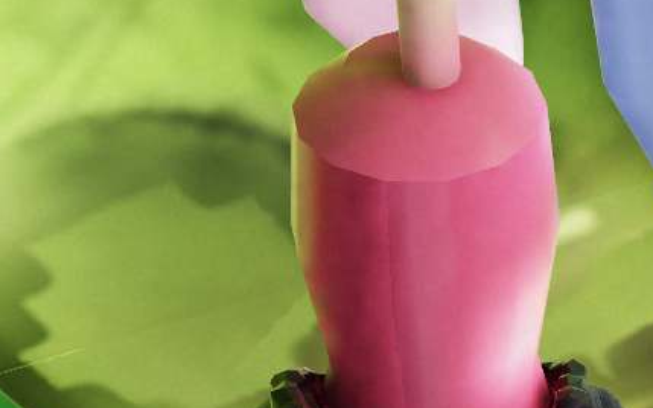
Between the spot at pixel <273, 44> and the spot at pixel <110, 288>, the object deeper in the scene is the spot at pixel <110, 288>.
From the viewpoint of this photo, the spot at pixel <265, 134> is 0.176 m away.
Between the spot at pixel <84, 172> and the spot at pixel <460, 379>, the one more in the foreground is the spot at pixel <460, 379>.
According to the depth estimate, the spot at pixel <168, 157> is 0.180 m from the camera.
